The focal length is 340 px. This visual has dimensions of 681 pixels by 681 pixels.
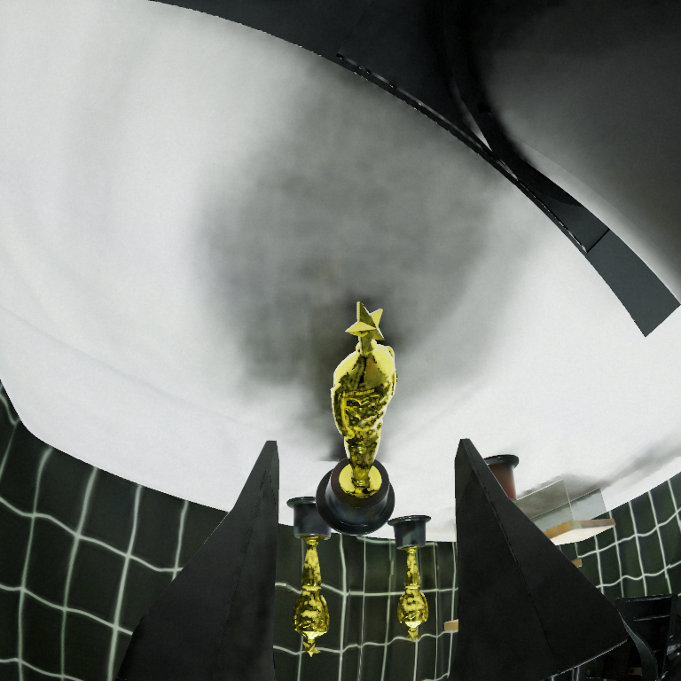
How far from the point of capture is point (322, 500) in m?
0.191

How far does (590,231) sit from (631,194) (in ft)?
0.215

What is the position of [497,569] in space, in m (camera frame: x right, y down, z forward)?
(0.040, 0.059, 0.066)

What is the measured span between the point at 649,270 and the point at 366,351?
0.334ft

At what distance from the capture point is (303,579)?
234 millimetres

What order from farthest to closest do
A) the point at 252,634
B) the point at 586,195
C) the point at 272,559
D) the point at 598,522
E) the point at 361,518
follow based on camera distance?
the point at 598,522 > the point at 361,518 > the point at 272,559 > the point at 252,634 > the point at 586,195

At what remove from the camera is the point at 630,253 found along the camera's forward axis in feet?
0.236

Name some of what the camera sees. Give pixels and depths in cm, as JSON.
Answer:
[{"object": "gold trophy", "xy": [363, 512], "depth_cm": 16.6}]

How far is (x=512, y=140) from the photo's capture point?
0.154ft

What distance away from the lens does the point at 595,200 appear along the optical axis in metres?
0.031

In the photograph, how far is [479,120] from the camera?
0.157ft

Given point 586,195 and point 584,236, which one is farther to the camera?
point 584,236

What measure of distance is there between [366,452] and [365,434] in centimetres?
1.2

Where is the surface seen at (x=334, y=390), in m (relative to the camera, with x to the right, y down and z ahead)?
(-0.002, 0.017, 0.112)

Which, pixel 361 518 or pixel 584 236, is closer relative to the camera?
pixel 584 236

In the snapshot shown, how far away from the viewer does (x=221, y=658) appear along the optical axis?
0.042 m

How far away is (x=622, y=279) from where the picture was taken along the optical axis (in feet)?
0.259
